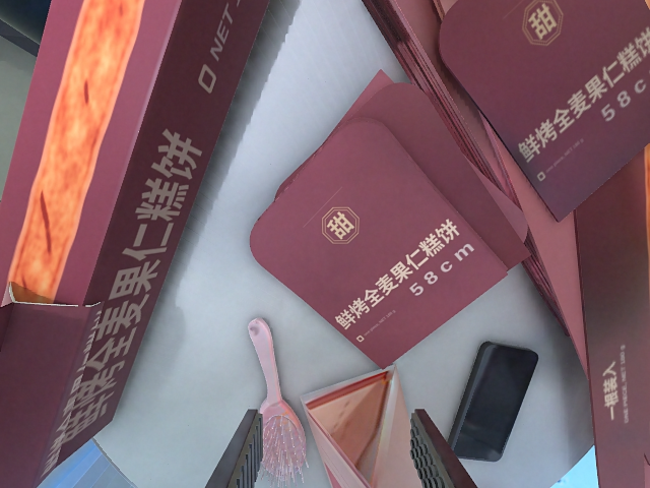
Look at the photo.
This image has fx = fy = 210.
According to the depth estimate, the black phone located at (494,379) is 238 mm from the camera.
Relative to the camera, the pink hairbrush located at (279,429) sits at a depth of 213 mm.
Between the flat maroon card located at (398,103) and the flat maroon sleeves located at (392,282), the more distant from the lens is the flat maroon sleeves.
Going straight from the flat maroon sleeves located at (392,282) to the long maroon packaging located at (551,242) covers 151 mm.
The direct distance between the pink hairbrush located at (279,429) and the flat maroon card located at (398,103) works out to 322 mm.
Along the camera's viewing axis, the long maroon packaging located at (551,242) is 193 mm out.
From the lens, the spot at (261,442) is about 99 mm away.
